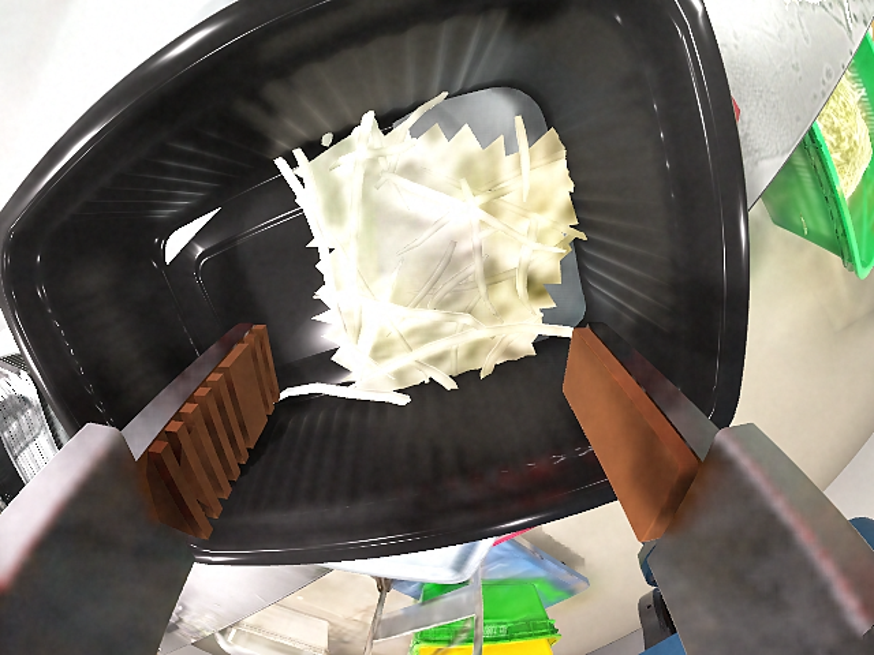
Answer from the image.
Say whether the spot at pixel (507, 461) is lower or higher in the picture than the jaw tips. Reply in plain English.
In the picture, the spot at pixel (507, 461) appears lower than the jaw tips.
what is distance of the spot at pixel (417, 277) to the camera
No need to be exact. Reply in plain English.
From the viewpoint of this photo, the spot at pixel (417, 277) is 11 cm away.
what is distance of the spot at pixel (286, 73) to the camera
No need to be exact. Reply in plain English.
From the viewpoint of this photo, the spot at pixel (286, 73) is 6 cm away.
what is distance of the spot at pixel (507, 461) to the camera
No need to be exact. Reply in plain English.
From the viewpoint of this photo, the spot at pixel (507, 461) is 9 cm away.
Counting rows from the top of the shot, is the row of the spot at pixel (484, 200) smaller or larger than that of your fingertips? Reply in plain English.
The row number is smaller for the spot at pixel (484, 200).
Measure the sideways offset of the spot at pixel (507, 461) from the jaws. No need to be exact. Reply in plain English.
The arm's lateral step to align the jaws with the spot at pixel (507, 461) is 2 cm to the right.
